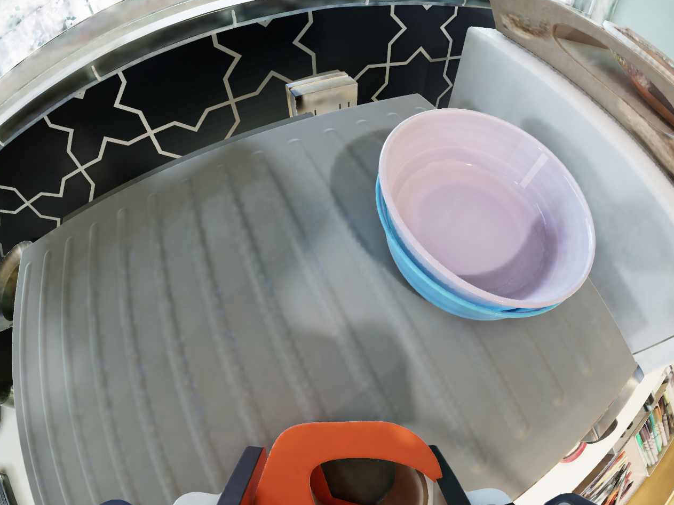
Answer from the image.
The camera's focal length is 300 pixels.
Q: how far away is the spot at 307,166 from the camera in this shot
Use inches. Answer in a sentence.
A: The distance from the camera to the spot at 307,166 is 8.0 inches.
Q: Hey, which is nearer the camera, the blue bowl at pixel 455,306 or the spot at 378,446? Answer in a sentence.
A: Between the blue bowl at pixel 455,306 and the spot at 378,446, the one that comes first in depth is the spot at 378,446.
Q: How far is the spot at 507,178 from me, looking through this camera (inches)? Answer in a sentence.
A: The z-distance from the camera to the spot at 507,178 is 6.6 inches.
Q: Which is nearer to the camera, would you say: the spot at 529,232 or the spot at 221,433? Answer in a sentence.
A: Looking at the spot at 529,232 and the spot at 221,433, the camera sits closer to the spot at 221,433.
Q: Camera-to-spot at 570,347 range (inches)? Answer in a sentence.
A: The spot at 570,347 lies at roughly 5.3 inches from the camera.
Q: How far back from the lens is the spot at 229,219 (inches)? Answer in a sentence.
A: The spot at 229,219 has a depth from the camera of 7.2 inches.
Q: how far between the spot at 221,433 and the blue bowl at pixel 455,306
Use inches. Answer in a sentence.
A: The 3D distance between the spot at 221,433 and the blue bowl at pixel 455,306 comes to 4.9 inches.
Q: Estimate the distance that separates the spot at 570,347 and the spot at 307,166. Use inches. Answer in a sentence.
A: The 3D distance between the spot at 570,347 and the spot at 307,166 comes to 8.1 inches.
